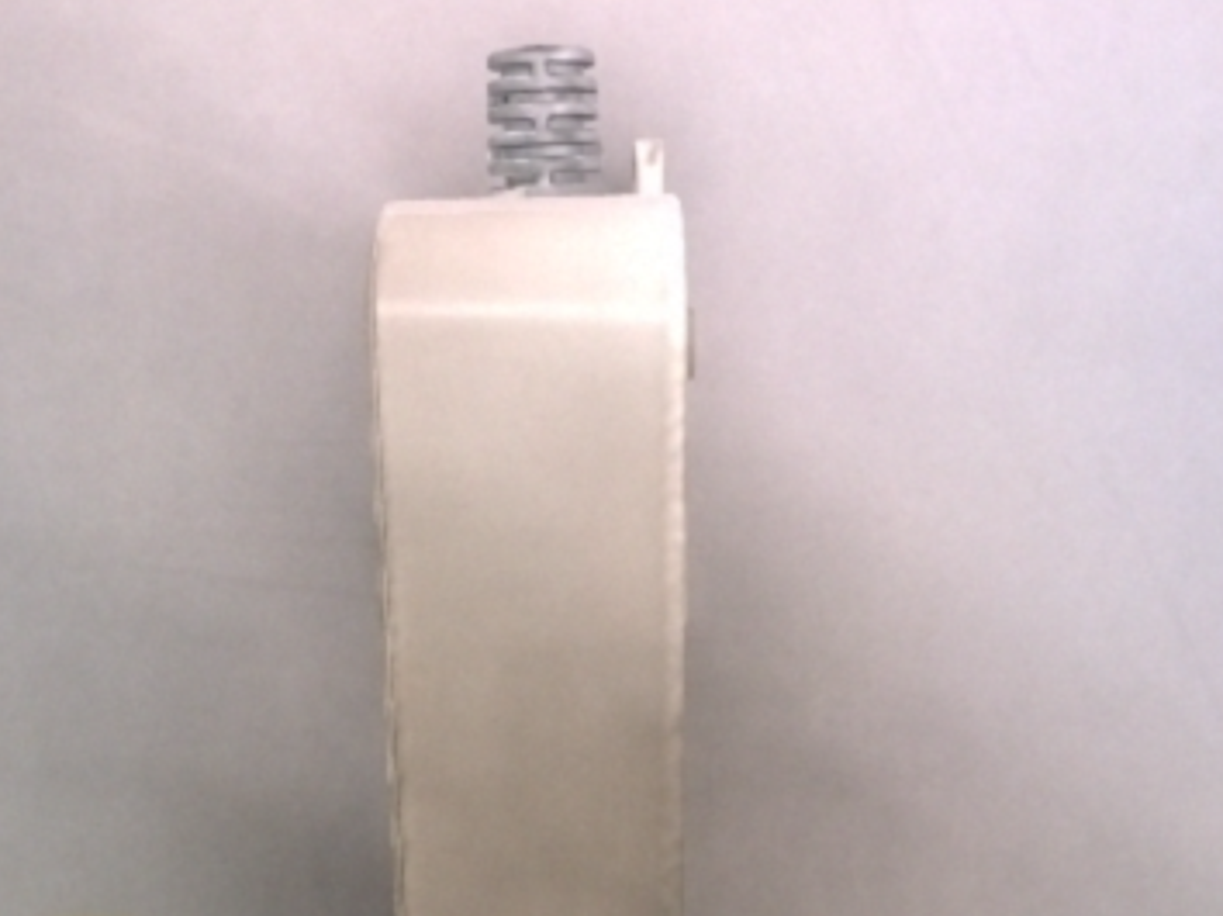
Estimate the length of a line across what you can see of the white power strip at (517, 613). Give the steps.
Real size ≈ 2.7 cm
Edge pixels: (380, 613), (687, 613)
Size in pixels = 687 - 380 = 307 px
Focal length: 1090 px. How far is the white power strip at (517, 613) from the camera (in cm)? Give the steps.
Depth = focal length * real size / size in pixels = 1090 * 2.7 / 307 = 9.6 cm
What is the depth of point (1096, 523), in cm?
16.4
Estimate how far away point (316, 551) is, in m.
0.169
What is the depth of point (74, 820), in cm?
17.9
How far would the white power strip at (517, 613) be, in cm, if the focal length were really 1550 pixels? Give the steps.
Depth = focal length * real size / size in pixels = 1550 * 2.7 / 307 = 13.6 cm
